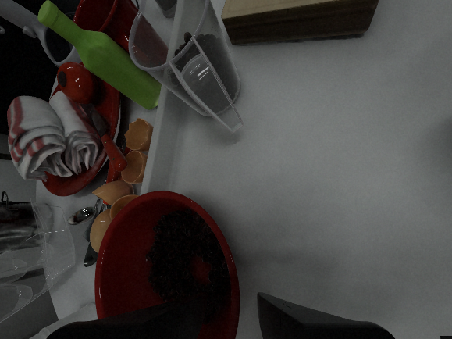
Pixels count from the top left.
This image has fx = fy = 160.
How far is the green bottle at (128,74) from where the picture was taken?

19.6 centimetres

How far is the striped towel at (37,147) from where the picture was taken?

22.0 centimetres

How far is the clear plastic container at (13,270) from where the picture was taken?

26.6 centimetres

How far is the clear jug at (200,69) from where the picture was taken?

11.5 centimetres

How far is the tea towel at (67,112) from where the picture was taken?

26.6 centimetres

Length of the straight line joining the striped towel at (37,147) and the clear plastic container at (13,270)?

22.2 centimetres

